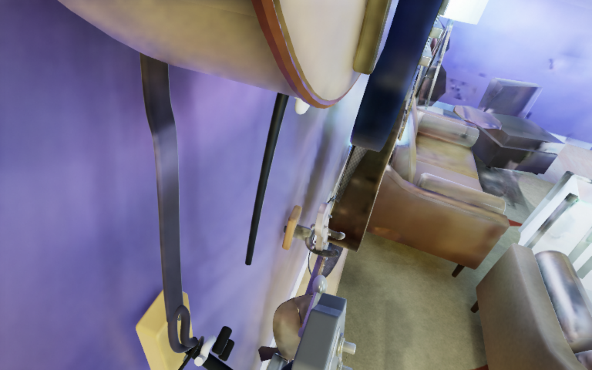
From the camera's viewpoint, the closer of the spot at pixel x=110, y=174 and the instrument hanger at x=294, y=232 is the spot at pixel x=110, y=174.
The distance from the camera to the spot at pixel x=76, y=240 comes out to 165 mm.
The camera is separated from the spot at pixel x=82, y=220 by 164 mm.
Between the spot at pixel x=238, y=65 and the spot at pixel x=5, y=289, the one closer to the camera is the spot at pixel x=238, y=65.
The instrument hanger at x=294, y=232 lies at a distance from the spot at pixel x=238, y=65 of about 688 mm.
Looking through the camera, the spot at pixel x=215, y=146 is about 281 mm away.
